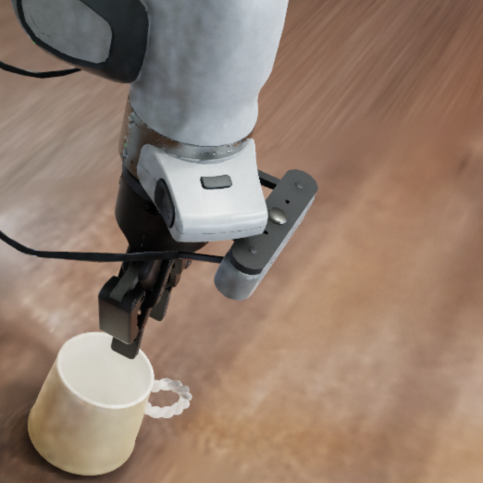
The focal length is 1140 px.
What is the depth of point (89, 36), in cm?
70.5
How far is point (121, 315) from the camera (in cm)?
81.8
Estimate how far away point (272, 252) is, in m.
0.771
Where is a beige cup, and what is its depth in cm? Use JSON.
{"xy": [79, 396], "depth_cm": 87.5}
